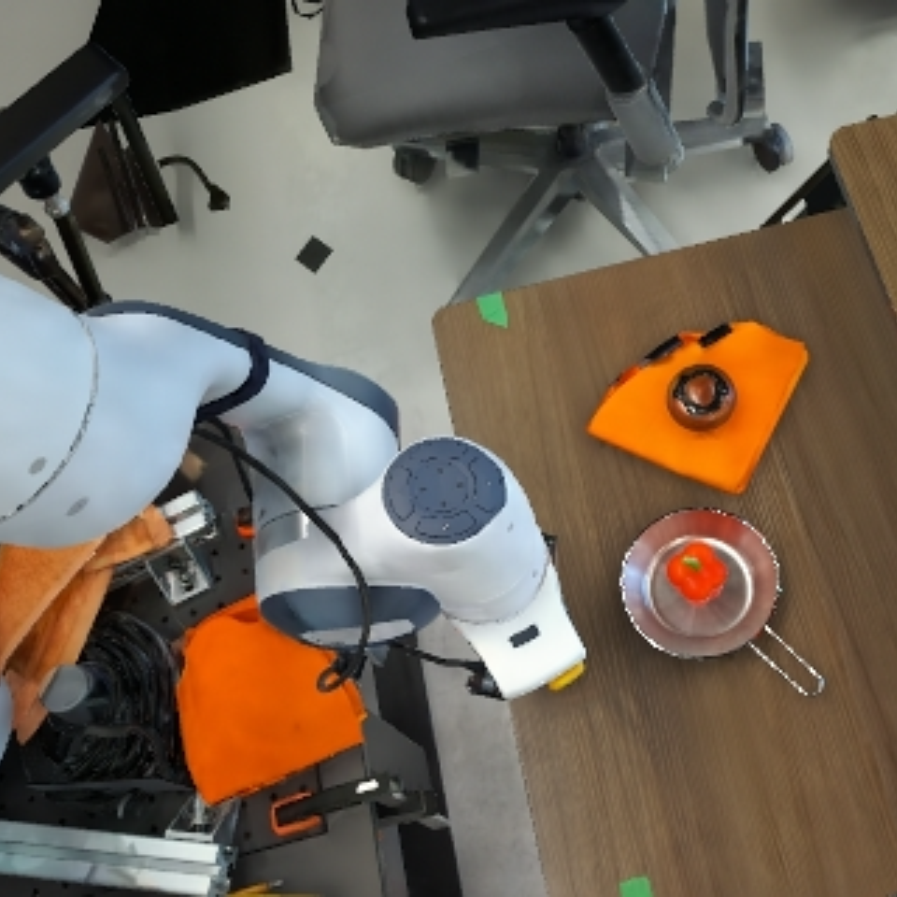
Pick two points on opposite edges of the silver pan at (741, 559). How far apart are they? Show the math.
True size ≈ 12.2 cm
Edge pixels: (713, 658), (753, 527)
Size in the image = √((753 − 713)² + (658 − 527)²) = 137 px
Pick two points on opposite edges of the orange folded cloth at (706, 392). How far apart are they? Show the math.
True size ≈ 13.9 cm
Edge pixels: (641, 361), (773, 425)
Size in the image = √((773 − 641)² + (425 − 361)²) = 147 px
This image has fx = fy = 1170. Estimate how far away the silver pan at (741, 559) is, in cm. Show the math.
Distance = focal length × true size / size in the image = 1170 × 12.2 / 137 = 104.2 cm
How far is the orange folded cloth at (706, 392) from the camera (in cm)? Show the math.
Distance = focal length × true size / size in the image = 1170 × 13.9 / 147 = 110.6 cm
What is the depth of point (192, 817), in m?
0.961
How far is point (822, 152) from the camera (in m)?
2.076
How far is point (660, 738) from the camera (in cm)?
98.4
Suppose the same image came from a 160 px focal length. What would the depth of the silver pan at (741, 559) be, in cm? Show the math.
Distance = focal length × true size / size in the image = 160 × 12.2 / 137 = 14.2 cm
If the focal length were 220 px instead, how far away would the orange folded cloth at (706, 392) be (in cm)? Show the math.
Distance = focal length × true size / size in the image = 220 × 13.9 / 147 = 20.8 cm
